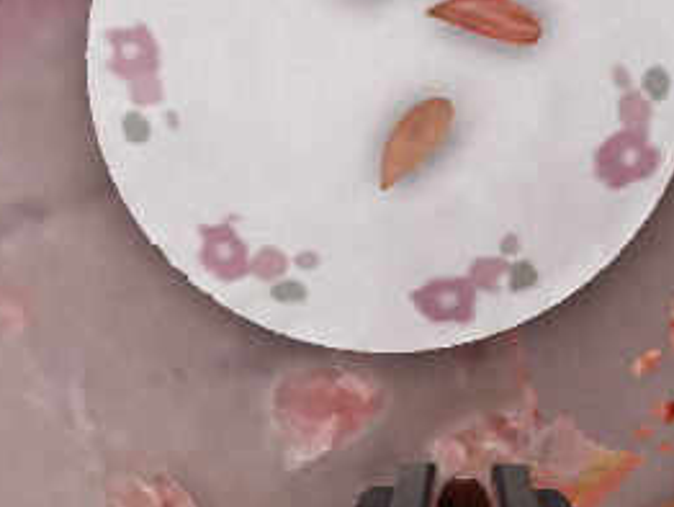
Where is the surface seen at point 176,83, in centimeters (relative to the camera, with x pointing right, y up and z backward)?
(-4.3, 4.5, -21.6)

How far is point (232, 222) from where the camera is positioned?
0.704 ft

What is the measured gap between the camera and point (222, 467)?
0.238 m

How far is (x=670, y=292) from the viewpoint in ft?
0.707

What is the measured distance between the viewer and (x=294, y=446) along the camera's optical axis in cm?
23.4

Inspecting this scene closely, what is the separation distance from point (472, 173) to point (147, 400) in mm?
114

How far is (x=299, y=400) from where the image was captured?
0.230 meters

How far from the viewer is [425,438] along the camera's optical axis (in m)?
0.229

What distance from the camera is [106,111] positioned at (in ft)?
0.682

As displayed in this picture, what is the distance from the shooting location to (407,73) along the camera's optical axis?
0.703 feet

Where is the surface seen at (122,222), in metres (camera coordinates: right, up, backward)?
(-0.062, 0.009, -0.234)

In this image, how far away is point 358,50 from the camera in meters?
0.215

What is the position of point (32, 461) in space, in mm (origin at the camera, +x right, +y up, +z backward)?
(-99, -64, -247)
